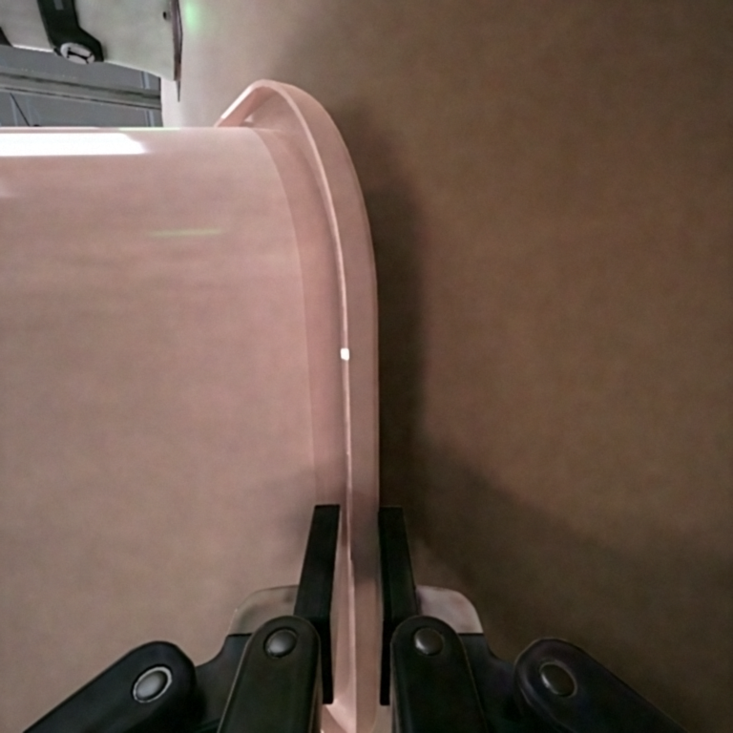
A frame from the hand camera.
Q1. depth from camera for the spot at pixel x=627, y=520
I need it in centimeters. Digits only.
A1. 6.5

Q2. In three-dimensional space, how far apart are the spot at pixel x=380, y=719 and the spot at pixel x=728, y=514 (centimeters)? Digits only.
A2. 18.6

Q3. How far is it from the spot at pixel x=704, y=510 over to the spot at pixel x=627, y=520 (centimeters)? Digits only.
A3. 1.2

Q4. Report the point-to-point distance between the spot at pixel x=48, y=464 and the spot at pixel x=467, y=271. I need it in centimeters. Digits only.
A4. 9.8

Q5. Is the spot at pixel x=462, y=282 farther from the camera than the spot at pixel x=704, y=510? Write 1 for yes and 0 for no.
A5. 1

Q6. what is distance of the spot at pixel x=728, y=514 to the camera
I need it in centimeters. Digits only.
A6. 5.2

